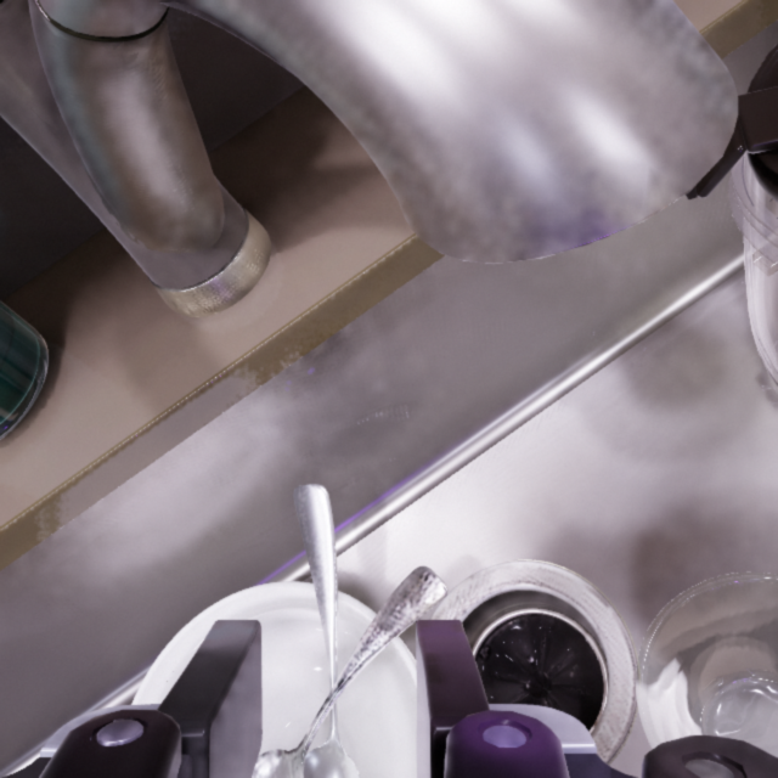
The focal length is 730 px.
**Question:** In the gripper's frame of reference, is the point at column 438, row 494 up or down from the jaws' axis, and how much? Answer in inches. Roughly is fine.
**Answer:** Down: 1 in

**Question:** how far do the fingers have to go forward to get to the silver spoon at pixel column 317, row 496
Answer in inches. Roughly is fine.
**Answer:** 10 in

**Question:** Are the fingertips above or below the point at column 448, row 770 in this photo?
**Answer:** Above

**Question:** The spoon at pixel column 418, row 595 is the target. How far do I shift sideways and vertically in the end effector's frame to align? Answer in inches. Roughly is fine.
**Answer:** Right: 1 in, then down: 2 in

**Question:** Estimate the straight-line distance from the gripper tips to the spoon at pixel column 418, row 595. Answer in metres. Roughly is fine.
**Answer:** 0.24 m

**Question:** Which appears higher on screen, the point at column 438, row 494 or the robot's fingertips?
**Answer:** The point at column 438, row 494

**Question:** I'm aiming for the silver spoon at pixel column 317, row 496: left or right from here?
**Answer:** Left

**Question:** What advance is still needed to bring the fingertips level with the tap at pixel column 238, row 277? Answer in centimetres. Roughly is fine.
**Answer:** 20 cm

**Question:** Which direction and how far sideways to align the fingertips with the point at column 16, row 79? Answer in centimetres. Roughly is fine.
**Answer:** Left: 11 cm

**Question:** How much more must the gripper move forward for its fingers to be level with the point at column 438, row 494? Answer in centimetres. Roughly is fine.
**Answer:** 33 cm

